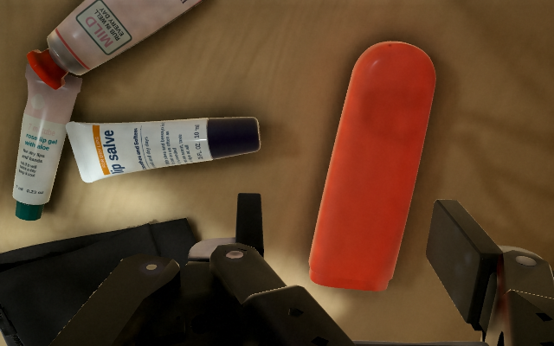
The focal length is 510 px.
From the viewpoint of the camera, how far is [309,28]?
22.2cm

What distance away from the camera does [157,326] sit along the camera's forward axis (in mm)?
113

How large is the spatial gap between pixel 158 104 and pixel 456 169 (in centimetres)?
14.6

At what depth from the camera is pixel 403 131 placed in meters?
0.22

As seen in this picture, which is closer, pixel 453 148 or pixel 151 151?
pixel 151 151

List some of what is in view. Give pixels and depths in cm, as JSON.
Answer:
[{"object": "red elongated case", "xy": [363, 242], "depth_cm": 24.2}, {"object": "white tube", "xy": [133, 153], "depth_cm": 22.3}]

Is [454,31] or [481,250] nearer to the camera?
[481,250]

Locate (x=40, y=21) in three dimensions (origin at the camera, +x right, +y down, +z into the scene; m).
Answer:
(-0.099, -0.063, 0.214)

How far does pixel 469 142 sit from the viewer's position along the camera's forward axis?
0.25 meters

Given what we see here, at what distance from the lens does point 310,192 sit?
9.93 inches

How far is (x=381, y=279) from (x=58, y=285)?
0.498 feet

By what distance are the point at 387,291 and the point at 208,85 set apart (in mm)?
145

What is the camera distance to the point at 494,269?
0.421ft

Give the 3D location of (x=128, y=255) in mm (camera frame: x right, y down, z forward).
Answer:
(-70, 39, 242)

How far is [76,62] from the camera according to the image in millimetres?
205

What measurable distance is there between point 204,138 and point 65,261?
0.09m

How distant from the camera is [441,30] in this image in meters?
0.23

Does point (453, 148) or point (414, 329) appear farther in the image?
point (414, 329)
